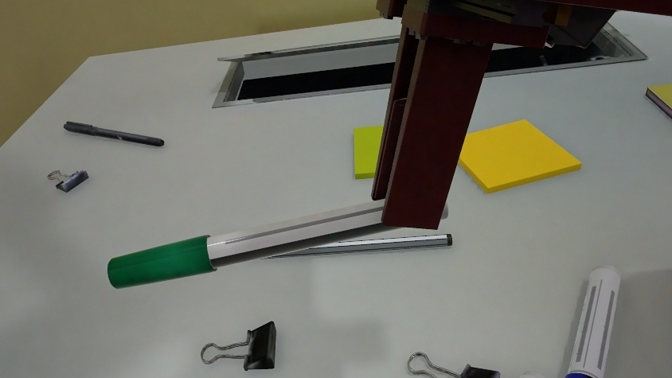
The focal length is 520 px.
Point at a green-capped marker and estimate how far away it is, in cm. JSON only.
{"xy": [295, 239], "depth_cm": 21.1}
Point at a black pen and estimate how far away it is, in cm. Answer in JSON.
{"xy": [87, 129], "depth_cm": 56.7}
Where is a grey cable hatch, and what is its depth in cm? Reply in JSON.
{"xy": [638, 53], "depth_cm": 51.5}
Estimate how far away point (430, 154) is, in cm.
18.7
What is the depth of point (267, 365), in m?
0.293
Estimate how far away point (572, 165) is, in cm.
38.6
